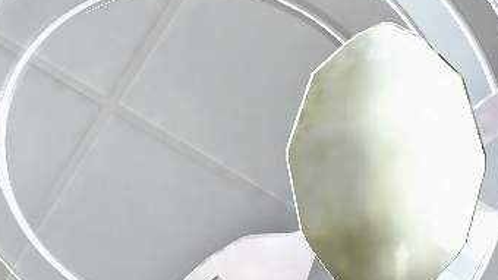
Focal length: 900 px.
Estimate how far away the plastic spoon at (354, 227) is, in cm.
14.7
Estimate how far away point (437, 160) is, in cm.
14.6
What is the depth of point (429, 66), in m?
0.138
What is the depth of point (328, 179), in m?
0.151
